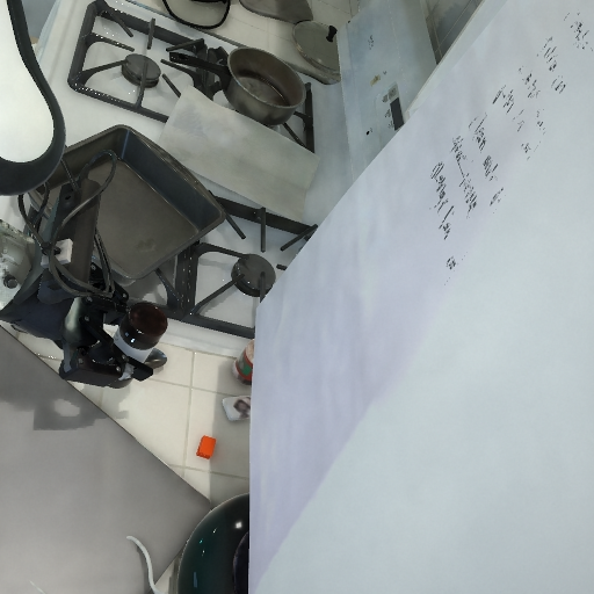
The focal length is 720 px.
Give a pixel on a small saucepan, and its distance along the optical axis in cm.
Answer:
(253, 96), 126.2 cm

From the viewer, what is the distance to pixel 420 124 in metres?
0.581

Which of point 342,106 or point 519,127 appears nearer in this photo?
point 519,127

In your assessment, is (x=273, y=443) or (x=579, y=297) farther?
(x=273, y=443)

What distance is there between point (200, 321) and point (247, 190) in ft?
1.025

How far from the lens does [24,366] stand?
84.0cm

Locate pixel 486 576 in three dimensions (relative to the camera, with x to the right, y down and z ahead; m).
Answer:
(0.100, 0.147, 0.376)

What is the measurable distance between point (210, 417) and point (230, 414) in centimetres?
2.6

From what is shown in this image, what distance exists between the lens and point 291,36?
5.069 ft

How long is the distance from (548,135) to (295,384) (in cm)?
32.3

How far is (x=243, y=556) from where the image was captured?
733 mm

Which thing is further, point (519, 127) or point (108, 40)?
point (108, 40)

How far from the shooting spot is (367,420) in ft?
1.716

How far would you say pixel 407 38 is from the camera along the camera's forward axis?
124.1 centimetres

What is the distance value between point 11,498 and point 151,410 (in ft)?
0.659

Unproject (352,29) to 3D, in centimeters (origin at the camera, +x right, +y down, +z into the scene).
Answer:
(10.8, -52.4, 140.2)

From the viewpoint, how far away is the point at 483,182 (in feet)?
1.569

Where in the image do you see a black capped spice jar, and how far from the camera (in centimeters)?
[139,348], 74.5 centimeters

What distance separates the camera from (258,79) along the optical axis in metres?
1.392

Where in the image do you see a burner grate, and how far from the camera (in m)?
(150, 29), 1.330 m
